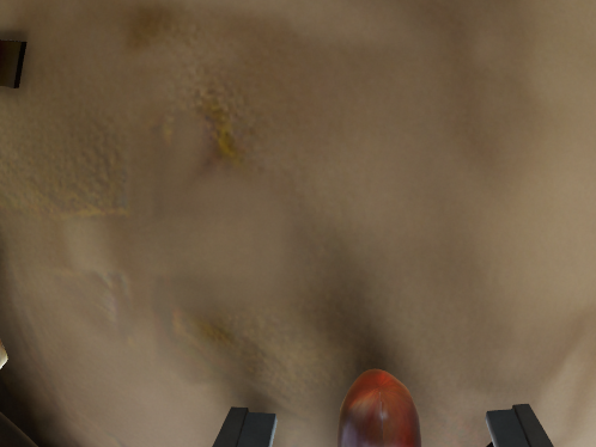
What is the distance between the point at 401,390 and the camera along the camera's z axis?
3.41 inches

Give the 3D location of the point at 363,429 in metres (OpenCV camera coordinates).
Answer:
(0.013, 0.042, 0.081)

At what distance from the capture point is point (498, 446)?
0.084 meters

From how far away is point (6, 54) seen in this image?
86 millimetres

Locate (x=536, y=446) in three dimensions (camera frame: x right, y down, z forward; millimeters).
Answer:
(54, 51, 80)

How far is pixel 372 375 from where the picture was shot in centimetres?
9.2

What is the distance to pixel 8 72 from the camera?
8.7 centimetres

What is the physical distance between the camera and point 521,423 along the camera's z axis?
0.290ft

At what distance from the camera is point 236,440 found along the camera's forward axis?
94mm

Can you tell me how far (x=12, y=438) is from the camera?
0.106m

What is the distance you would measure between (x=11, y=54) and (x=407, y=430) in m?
0.126

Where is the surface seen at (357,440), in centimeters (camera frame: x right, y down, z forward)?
(1.2, 4.5, 8.2)

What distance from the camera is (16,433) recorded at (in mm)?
111
